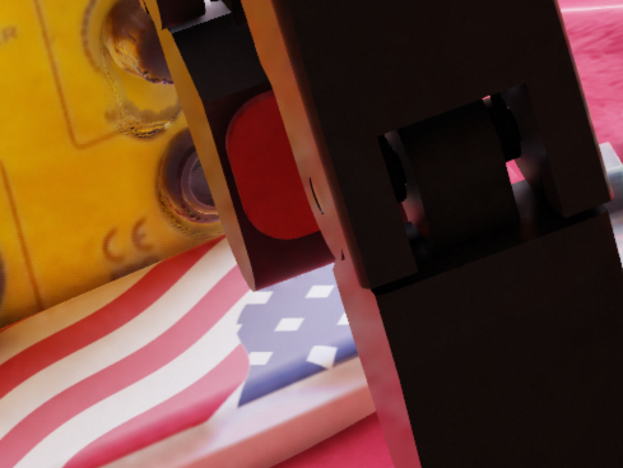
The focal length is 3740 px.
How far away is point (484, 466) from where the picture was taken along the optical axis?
57.9 cm

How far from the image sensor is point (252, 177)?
0.687 metres

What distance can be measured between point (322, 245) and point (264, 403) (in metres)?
0.042

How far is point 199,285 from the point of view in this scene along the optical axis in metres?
0.768

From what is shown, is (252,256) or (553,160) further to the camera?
(252,256)

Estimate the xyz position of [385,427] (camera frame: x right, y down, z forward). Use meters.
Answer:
(0.012, 0.031, 0.598)

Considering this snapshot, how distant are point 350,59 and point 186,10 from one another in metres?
0.142

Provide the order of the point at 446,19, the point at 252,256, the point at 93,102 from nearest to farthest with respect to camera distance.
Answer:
the point at 446,19
the point at 252,256
the point at 93,102

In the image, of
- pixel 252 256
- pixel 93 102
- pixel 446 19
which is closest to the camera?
pixel 446 19

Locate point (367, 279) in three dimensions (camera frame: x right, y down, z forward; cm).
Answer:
(0.8, 0.7, 55.6)

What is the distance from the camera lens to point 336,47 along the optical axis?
21.44 inches

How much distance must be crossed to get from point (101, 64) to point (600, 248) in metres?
0.222

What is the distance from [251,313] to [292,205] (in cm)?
6.5

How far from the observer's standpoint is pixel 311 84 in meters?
0.545

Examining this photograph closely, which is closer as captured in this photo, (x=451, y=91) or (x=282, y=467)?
(x=451, y=91)

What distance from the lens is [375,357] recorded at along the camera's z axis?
0.581 metres

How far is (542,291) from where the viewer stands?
56.5 cm

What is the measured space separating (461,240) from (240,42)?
0.429ft

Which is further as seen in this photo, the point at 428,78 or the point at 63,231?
the point at 63,231

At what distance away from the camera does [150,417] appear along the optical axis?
2.377 feet

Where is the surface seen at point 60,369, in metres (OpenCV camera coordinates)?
(-0.050, 0.027, 0.749)

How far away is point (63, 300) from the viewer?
0.782 m
